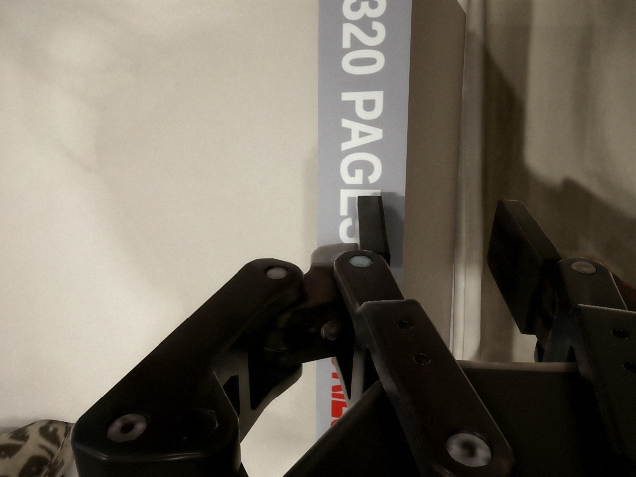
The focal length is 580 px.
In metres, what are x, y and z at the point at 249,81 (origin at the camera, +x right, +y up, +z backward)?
(-0.032, 0.073, -0.270)

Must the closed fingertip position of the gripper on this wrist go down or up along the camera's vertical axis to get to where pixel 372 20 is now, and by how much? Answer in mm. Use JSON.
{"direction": "up", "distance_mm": 58}

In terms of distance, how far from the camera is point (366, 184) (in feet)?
0.565

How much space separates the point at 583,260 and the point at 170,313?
228mm

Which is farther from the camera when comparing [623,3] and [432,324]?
[623,3]

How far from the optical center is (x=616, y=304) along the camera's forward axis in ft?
0.371

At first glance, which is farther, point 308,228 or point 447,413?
point 308,228

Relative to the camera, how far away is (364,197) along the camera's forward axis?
0.164m

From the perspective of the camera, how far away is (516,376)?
9.8 cm

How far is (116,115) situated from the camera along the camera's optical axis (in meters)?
0.287

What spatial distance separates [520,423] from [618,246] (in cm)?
10.7

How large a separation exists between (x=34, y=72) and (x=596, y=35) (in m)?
0.257

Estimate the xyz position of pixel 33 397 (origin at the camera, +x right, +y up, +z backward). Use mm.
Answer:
(-167, -93, -339)

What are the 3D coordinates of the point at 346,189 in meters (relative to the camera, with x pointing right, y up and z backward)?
(0.008, 0.015, -0.175)

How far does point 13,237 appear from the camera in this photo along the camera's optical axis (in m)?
0.320

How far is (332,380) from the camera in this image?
0.186m

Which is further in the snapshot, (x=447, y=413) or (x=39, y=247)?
(x=39, y=247)

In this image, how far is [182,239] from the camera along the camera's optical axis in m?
0.296

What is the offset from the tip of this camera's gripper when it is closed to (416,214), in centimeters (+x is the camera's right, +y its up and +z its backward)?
(-0.3, 0.4, -1.3)

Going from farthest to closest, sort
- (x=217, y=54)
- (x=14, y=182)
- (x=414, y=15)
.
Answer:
(x=14, y=182)
(x=217, y=54)
(x=414, y=15)

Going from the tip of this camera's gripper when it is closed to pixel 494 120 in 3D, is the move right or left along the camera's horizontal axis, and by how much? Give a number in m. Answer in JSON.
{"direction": "right", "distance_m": 0.042}

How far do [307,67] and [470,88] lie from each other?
74 millimetres

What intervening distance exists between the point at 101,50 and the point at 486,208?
0.654ft

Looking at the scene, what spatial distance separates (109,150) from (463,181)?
17.6 centimetres

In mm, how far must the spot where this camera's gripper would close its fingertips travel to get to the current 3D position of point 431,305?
59

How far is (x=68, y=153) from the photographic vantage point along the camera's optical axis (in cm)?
29.8

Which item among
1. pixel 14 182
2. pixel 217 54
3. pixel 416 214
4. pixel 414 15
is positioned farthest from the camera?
pixel 14 182
